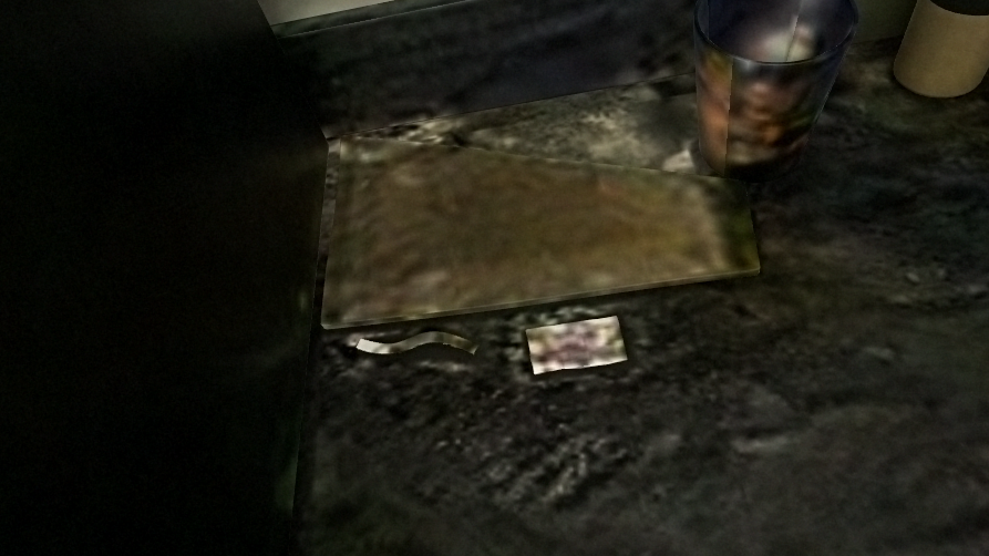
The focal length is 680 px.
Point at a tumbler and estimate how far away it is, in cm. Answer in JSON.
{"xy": [787, 26], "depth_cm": 43.4}
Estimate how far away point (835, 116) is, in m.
0.48
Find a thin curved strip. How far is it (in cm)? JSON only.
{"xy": [466, 346], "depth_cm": 42.5}
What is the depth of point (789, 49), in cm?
44.4
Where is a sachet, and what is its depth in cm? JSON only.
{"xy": [593, 345], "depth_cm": 40.9}
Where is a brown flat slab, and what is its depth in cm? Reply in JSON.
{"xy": [564, 220], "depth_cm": 46.3}
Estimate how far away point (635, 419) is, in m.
0.38
